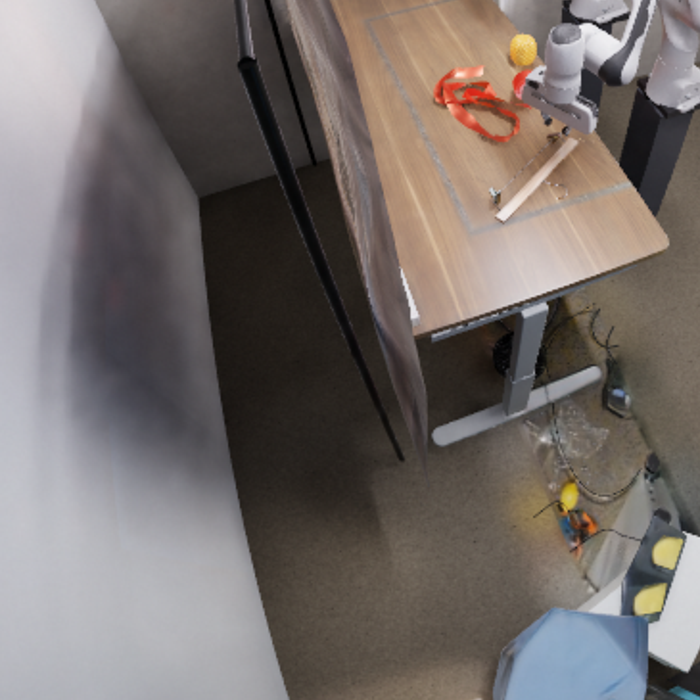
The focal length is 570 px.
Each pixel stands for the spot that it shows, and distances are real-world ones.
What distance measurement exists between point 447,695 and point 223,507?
0.980 m

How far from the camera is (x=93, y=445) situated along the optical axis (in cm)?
122.9

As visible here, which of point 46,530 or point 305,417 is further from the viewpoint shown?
point 305,417

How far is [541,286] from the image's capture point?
126.9 cm

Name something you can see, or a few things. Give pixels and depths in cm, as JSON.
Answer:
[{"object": "blue bin", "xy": [557, 676], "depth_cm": 133.7}, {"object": "white rectangular slab", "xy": [695, 570], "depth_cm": 148.5}]

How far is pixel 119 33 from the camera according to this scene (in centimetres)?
187.0

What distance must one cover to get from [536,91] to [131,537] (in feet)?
4.669

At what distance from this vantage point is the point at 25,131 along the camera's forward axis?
1.183m

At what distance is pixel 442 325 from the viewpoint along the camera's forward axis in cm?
128.2

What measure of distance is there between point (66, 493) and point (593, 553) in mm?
1596

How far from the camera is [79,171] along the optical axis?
1466 millimetres

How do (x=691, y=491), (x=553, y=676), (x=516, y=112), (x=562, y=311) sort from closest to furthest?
(x=553, y=676), (x=516, y=112), (x=691, y=491), (x=562, y=311)

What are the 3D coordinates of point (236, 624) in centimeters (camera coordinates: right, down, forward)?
(-35.9, 87.0, 165.0)

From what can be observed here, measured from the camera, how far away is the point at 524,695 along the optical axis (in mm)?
1335

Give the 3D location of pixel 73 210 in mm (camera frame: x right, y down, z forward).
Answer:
(-754, -337, 1397)

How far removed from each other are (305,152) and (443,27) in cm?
107.6

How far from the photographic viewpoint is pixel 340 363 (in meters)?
2.254

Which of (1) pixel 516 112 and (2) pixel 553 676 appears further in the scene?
(1) pixel 516 112
